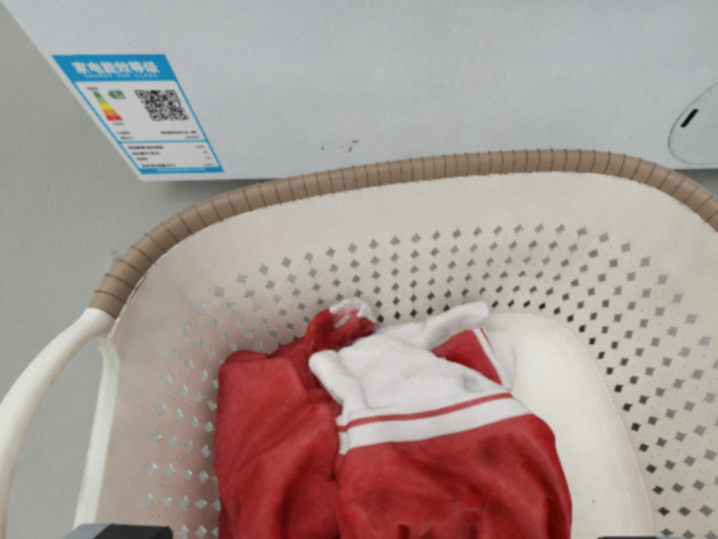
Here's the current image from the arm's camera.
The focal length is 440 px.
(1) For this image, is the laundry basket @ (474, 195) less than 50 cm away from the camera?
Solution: Yes
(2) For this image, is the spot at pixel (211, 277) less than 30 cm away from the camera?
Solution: Yes
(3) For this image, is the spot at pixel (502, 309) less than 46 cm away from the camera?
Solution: Yes
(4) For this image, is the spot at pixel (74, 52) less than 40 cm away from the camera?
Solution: Yes
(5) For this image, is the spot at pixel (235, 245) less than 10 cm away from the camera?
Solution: No
